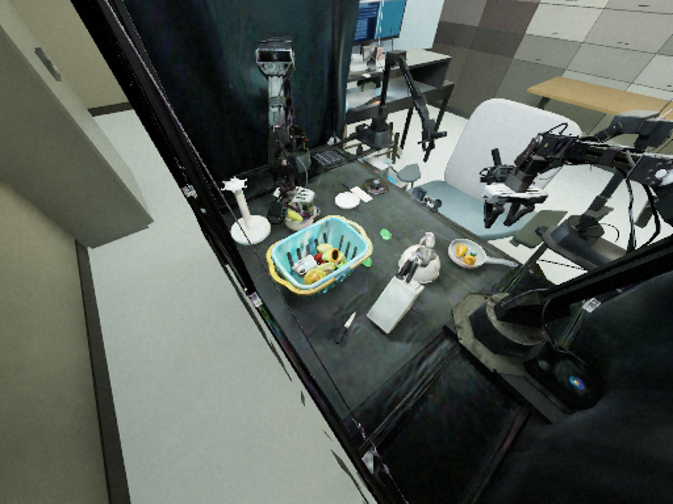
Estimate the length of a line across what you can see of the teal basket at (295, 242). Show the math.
Actual size ≈ 18.9 cm
Opposite edges: (302, 229), (337, 284)
Size in the image = √((337 − 302)² + (284 − 229)²) = 65 px
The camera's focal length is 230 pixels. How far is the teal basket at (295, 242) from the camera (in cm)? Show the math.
Distance from the camera = focal length × actual size ÷ size in the image = 230 × 18.9 ÷ 65 = 66.9 cm
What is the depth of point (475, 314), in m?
0.568
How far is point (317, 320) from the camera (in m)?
0.629
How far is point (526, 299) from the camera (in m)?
0.444
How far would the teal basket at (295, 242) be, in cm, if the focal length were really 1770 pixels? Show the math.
Distance from the camera = focal length × actual size ÷ size in the image = 1770 × 18.9 ÷ 65 = 514.7 cm
